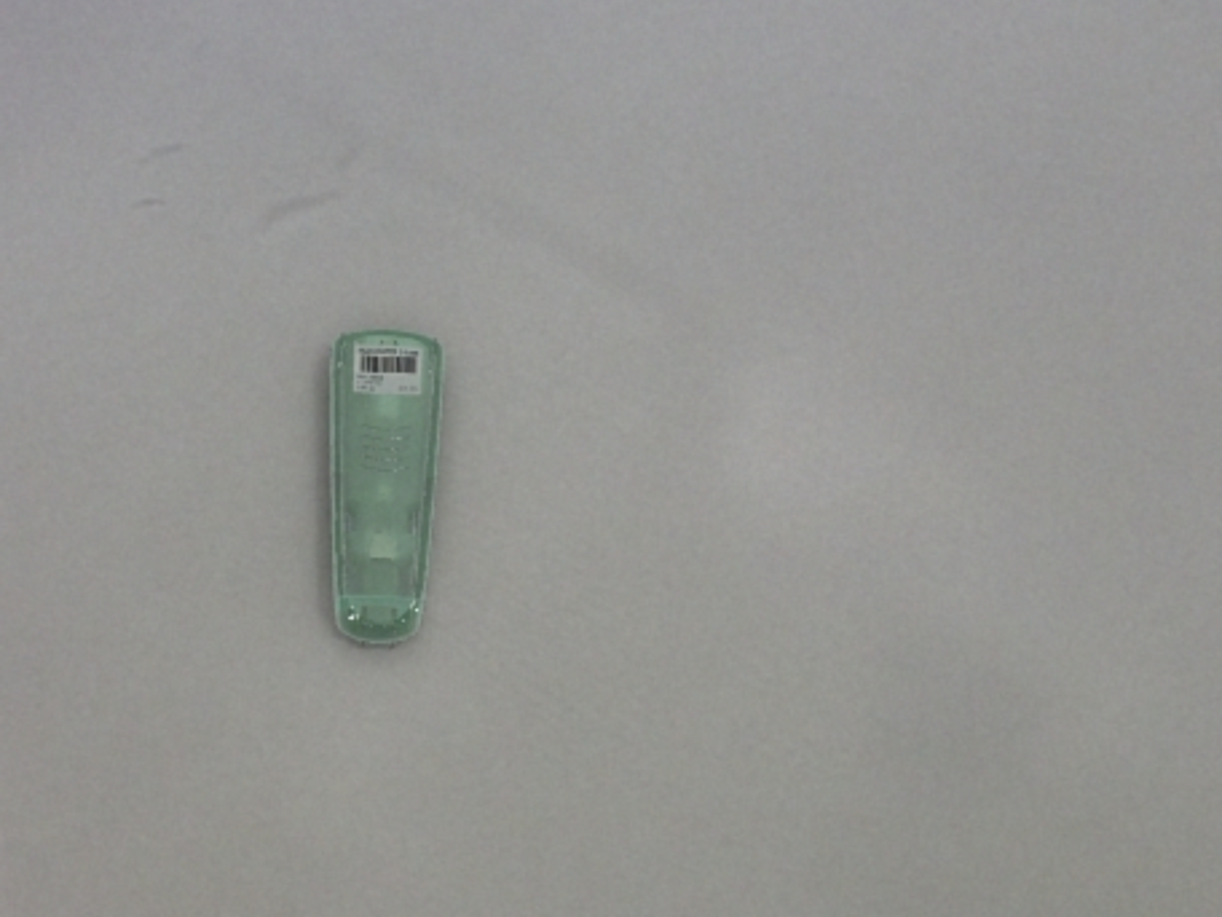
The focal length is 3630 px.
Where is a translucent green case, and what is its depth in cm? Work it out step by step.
Location: (363, 457)
Opposite edges: (330, 471), (436, 471)
Span in pixels = 436 - 330 = 106 px
Physical span ≈ 2.6 cm
Depth = focal length × physical span / span in pixels = 3630 × 2.6 / 106 = 89.0 cm
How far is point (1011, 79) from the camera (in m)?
0.996
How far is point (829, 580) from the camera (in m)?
0.898
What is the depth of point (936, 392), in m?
0.934
